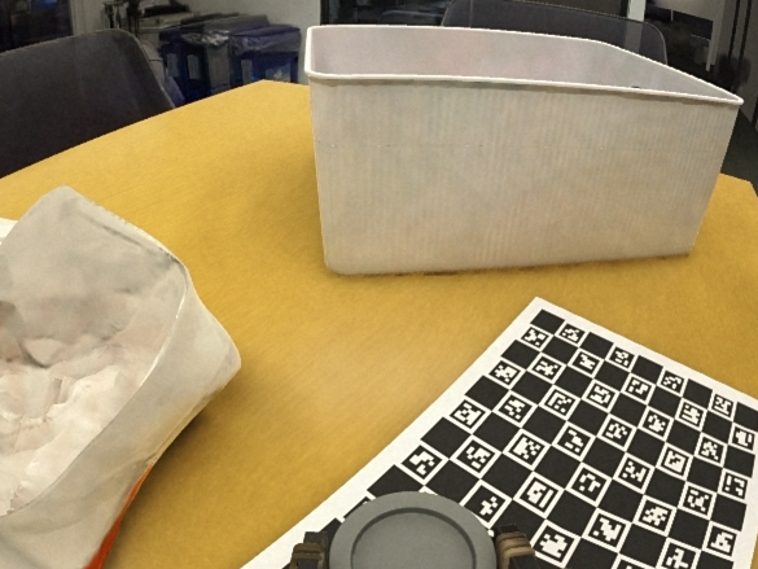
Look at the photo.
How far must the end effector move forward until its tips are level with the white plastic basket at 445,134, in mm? 197 mm along the approach axis.
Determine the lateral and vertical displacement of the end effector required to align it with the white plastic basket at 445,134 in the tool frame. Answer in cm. Move 4.1 cm to the right and 17.2 cm up.
